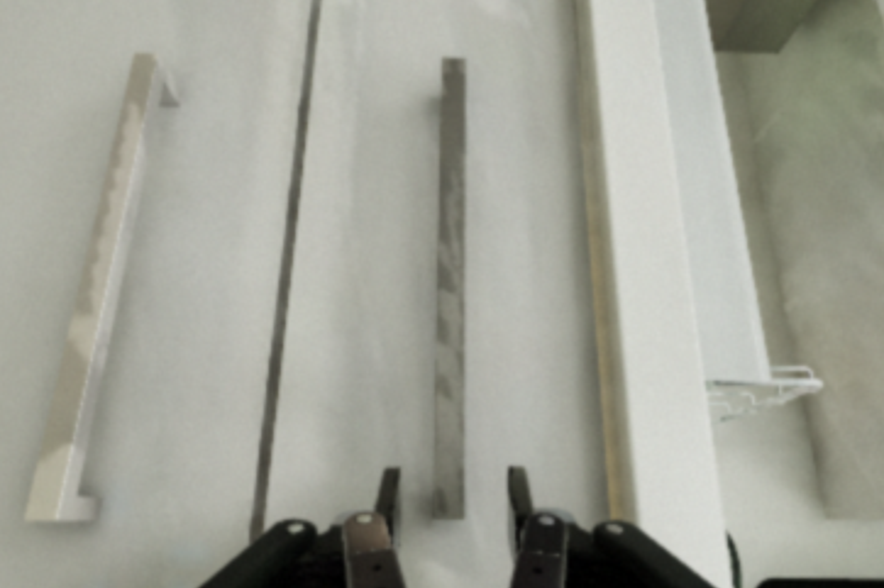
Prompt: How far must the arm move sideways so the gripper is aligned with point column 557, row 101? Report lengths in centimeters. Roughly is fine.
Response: Right: 6 cm

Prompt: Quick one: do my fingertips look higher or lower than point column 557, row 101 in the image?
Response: Lower

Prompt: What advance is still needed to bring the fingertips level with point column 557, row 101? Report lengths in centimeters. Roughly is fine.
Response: 15 cm

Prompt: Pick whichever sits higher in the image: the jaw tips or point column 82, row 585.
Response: The jaw tips

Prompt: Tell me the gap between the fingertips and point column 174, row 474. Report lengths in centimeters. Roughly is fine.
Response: 13 cm

